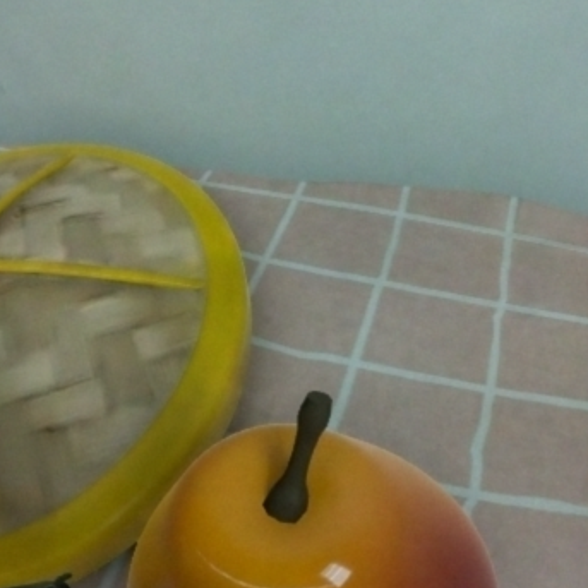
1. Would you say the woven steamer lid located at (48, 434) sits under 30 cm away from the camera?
Yes.
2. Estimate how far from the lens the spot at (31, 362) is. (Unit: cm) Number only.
18.1
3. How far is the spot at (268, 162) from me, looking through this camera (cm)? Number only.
28.5
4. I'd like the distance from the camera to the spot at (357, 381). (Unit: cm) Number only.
20.2
